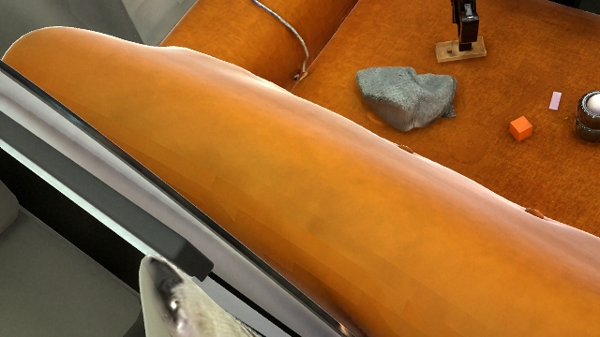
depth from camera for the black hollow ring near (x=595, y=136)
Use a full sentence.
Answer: The black hollow ring near (x=595, y=136) has a depth from the camera of 1011 mm.
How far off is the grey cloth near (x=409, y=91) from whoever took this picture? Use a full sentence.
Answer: From the look of it, the grey cloth near (x=409, y=91) is 1067 mm from the camera.
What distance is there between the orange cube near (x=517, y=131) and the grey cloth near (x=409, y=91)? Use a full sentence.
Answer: The grey cloth near (x=409, y=91) lies at a distance from the orange cube near (x=517, y=131) of about 186 mm.
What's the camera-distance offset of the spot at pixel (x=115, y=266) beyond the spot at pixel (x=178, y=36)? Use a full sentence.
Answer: The offset in depth of the spot at pixel (x=115, y=266) relative to the spot at pixel (x=178, y=36) is 428 mm.
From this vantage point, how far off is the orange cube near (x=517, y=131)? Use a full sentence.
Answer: The distance between the lens and the orange cube near (x=517, y=131) is 1043 mm.
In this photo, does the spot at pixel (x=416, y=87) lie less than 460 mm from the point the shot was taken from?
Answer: No
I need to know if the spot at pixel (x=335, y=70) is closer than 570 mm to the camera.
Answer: No
